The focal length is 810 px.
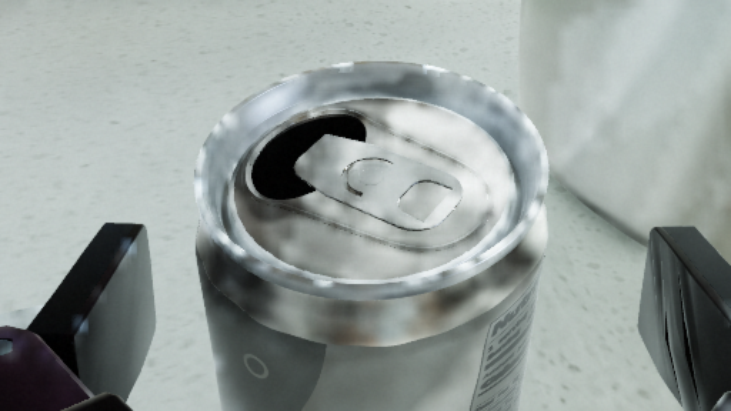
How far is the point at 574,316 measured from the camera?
11.86 inches

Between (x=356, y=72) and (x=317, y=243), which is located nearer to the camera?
(x=317, y=243)

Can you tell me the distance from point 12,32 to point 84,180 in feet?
0.440

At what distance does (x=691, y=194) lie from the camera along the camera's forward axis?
0.288 meters

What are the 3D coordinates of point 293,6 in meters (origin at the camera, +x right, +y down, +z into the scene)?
(-0.040, -0.112, 0.455)

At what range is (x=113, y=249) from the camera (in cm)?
12.6

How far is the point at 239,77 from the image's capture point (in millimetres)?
406

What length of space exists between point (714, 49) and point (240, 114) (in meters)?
0.169

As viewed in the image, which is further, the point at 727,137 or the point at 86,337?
the point at 727,137

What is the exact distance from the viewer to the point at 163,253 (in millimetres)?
321

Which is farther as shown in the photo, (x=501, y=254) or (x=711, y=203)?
(x=711, y=203)

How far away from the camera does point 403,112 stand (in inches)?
5.53

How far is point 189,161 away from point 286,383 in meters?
0.251

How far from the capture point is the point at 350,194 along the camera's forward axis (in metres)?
0.126

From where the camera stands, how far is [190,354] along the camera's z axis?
28.7 centimetres

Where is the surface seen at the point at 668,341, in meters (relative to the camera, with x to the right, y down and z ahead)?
(0.047, 0.021, 0.127)

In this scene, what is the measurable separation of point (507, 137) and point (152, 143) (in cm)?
26.4
